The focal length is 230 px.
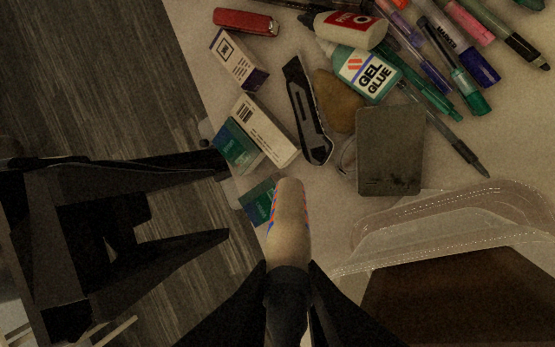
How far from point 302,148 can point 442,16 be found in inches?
7.70

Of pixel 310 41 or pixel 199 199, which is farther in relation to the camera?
pixel 199 199

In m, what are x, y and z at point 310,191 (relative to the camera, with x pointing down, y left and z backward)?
(0.026, -0.049, -0.336)

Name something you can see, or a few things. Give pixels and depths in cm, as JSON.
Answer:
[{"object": "clear bin", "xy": [376, 246], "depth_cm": 23.4}, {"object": "yellow-brown teardrop block", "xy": [336, 111], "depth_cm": 28.4}, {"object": "pale green pen", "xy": [516, 44], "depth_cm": 20.9}]

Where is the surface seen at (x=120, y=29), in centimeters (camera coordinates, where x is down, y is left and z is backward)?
(-93.8, 102.2, -149.5)

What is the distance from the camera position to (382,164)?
26.1 cm

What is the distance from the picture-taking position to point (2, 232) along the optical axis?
0.359ft

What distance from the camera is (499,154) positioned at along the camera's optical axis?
23.6 cm

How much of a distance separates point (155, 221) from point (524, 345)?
1.932m

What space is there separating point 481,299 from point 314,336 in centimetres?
19.7

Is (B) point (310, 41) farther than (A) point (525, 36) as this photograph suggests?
Yes

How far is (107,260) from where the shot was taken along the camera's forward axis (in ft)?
0.578

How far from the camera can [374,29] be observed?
0.224 metres

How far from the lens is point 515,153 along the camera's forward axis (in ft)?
0.755

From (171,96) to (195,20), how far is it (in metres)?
1.196

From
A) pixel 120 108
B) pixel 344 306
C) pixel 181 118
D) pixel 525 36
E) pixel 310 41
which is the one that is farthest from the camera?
pixel 120 108

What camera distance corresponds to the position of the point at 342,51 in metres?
0.261

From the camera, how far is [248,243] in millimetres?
1378
